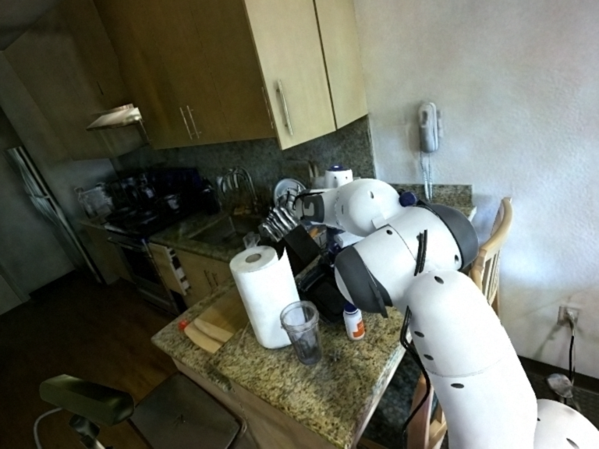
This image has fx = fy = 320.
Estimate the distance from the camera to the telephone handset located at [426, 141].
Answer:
1402 mm
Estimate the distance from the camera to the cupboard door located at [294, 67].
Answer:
1196 mm
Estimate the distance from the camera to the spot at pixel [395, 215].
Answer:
499 mm
